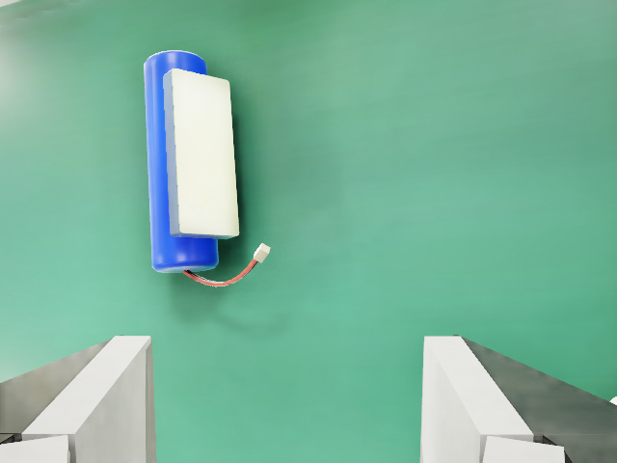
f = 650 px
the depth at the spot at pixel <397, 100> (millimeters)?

Depth: 186 mm.

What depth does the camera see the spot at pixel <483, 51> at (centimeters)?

17.8 cm.

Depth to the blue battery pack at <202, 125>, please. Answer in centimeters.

It's about 19.0 cm away.

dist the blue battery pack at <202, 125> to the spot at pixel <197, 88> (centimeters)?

My estimate is 1.1 cm.

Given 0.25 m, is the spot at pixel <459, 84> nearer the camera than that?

yes

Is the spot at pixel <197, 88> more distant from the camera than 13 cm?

yes

